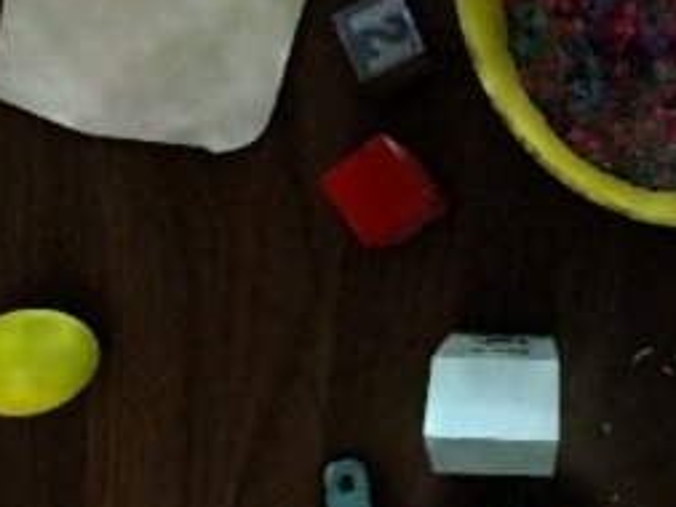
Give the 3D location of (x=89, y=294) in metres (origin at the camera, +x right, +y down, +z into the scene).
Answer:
(-0.108, 0.026, 0.329)

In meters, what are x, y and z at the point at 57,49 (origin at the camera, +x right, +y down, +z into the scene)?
(-0.108, -0.083, 0.321)

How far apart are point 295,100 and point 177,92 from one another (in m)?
0.051

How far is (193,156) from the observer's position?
0.307m

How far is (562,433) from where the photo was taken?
25.4cm

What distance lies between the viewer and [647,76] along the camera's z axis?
0.669 ft

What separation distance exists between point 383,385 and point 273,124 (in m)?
0.131

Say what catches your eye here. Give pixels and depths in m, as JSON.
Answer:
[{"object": "toy carton", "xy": [492, 390], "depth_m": 0.203}]

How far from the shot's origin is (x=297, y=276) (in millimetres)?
294

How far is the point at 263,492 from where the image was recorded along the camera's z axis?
1.010ft

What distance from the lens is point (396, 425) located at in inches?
11.12

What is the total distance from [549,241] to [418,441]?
122mm

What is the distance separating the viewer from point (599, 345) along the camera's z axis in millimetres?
246

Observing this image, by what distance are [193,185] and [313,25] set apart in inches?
3.61

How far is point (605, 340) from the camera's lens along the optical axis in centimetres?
24.5
